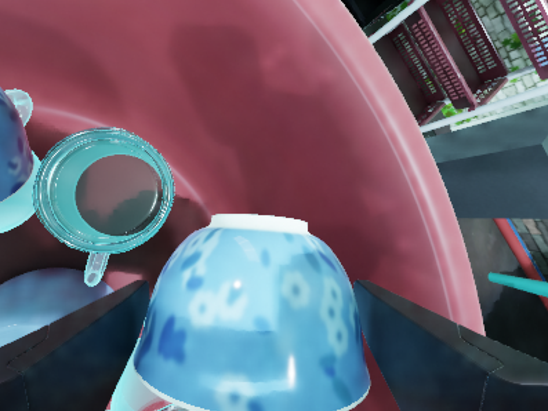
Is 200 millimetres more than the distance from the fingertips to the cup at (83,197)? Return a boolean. true
